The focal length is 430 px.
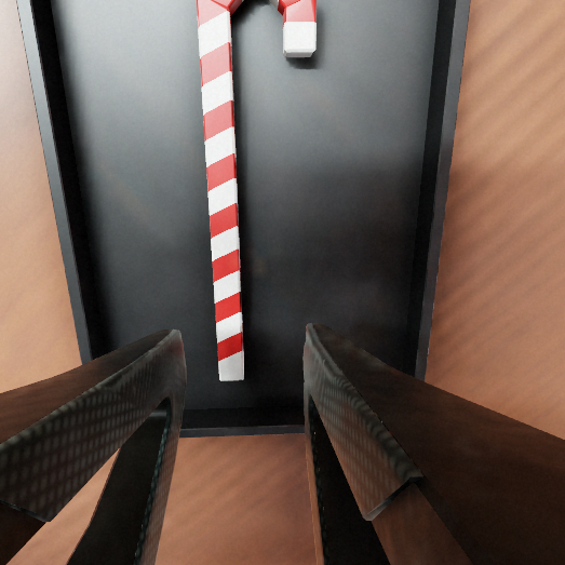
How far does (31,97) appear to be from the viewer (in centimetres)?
10.2

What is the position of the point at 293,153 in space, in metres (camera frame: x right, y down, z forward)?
(0.002, -0.031, 0.106)

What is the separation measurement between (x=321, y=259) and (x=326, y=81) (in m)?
0.04

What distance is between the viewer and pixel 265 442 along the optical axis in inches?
5.29

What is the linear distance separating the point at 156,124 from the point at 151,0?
25mm

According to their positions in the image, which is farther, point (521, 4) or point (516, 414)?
point (516, 414)

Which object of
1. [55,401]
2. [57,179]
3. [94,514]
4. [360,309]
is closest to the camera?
[55,401]

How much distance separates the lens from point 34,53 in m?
0.09

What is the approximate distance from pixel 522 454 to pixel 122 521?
6.0 cm

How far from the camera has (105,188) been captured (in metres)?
0.10

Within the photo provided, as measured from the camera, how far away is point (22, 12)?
0.281 feet

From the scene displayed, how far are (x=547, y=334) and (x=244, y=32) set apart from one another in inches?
4.57

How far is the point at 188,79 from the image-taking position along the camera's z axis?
100 mm

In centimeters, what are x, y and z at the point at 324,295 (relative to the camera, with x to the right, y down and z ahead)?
(1.1, 0.4, 11.7)

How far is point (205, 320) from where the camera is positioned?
0.12 meters

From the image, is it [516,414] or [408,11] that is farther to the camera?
[516,414]

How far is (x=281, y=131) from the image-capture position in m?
0.10

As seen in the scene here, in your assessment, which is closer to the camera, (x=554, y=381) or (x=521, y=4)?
(x=521, y=4)

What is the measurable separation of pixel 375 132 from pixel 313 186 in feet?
0.06

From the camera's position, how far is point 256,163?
106 millimetres

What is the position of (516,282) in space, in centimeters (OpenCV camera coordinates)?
(6.6, 0.0, 12.4)

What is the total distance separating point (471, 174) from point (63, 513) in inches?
6.37

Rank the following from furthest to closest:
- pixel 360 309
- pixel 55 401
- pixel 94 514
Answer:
pixel 360 309 → pixel 94 514 → pixel 55 401
